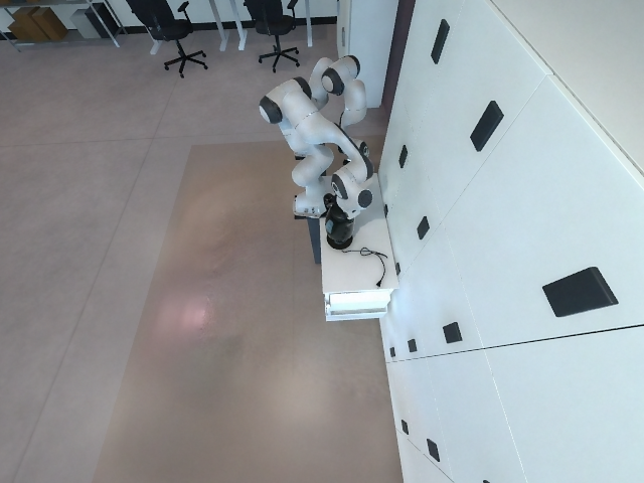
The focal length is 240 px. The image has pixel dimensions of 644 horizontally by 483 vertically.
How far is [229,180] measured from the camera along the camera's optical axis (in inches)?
105.06

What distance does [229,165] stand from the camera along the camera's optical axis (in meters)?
2.774

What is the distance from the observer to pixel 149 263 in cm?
225.0

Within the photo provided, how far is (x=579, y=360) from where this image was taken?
35.9 centimetres

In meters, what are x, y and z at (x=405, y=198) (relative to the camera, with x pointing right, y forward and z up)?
(0.386, 1.117, 0.199)

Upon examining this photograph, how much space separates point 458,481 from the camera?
76.6 centimetres

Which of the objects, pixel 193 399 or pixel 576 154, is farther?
pixel 193 399

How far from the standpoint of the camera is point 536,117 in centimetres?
40.6

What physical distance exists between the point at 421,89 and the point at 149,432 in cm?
248.1

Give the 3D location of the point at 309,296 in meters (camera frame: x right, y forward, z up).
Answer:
(-0.100, 2.033, -0.452)

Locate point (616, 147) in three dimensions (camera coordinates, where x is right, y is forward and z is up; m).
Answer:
(0.382, 0.304, 0.122)

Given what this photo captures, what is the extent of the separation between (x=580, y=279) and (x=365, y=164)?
0.714 m

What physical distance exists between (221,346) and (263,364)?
1.158 ft

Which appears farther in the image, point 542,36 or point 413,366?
point 413,366

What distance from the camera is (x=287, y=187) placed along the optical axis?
2.587 metres

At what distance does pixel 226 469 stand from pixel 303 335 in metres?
0.898

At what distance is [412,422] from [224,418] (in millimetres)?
1230

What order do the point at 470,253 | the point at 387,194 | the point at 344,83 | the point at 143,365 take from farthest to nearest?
the point at 143,365, the point at 387,194, the point at 344,83, the point at 470,253

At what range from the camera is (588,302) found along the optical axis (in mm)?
332

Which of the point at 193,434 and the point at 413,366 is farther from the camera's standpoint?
the point at 193,434

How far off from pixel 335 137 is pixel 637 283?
84.1 cm

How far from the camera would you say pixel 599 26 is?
446mm

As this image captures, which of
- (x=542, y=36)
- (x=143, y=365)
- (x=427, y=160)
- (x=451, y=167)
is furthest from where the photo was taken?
(x=143, y=365)
